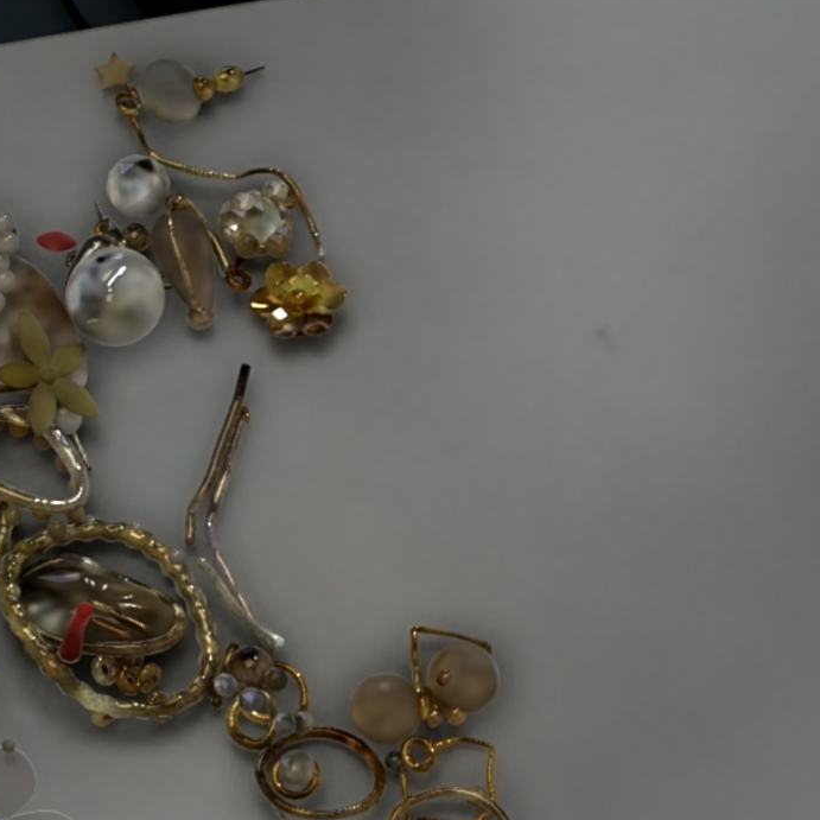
The large glossy ball at (122, 290) less wide than 30 millimetres?
[A] Yes
[B] No
[A] Yes
The beige round bead at (463, 686) less wide than 30 millimetres?
[A] Yes
[B] No
[A] Yes
What is the true 3D distance from the thin metallic rod at (224, 471) to the beige round bead at (463, 686)?
[A] 29 millimetres
[B] 16 millimetres
[C] 53 millimetres
[C] 53 millimetres
